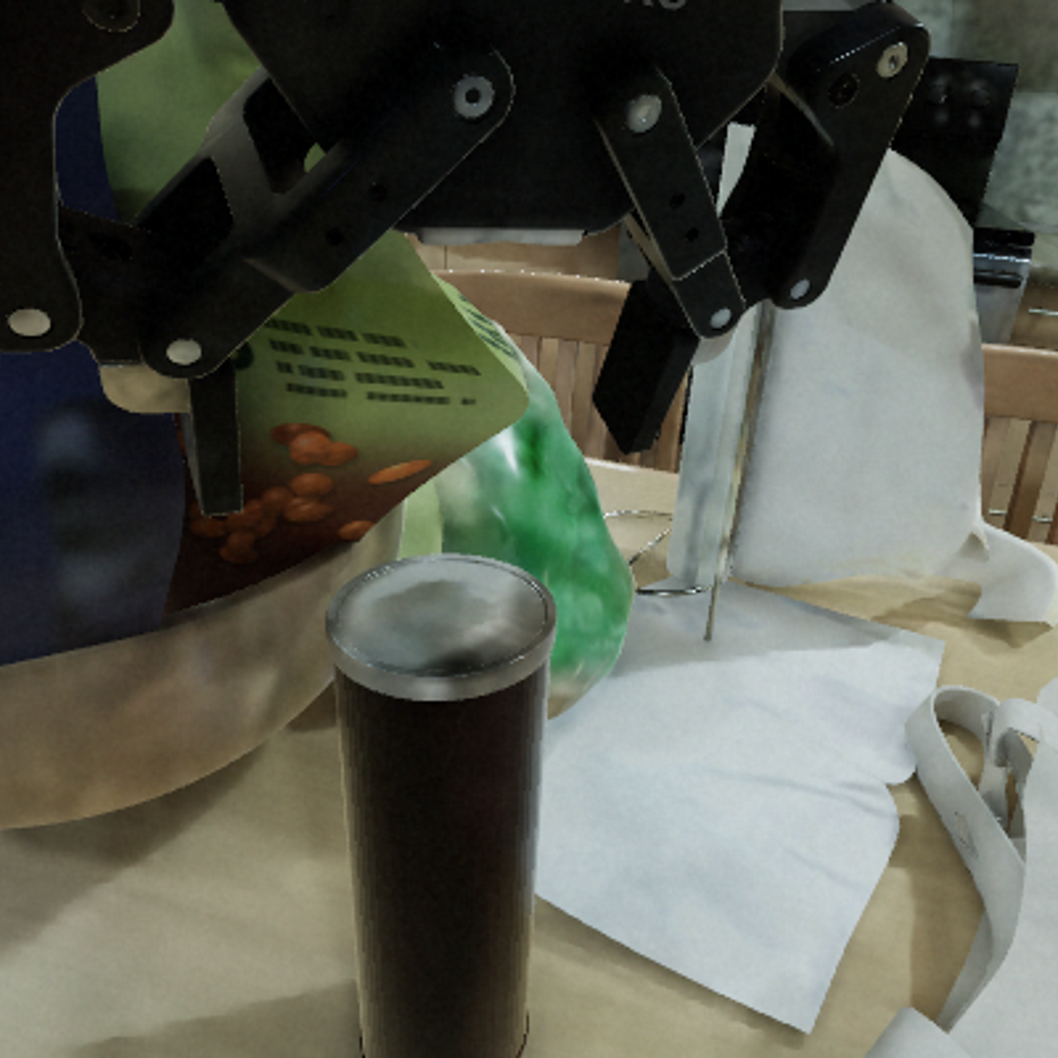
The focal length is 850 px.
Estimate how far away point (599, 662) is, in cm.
44.6
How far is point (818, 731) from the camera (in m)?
0.443
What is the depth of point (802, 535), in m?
0.551
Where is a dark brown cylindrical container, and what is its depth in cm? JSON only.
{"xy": [466, 768], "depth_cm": 20.5}
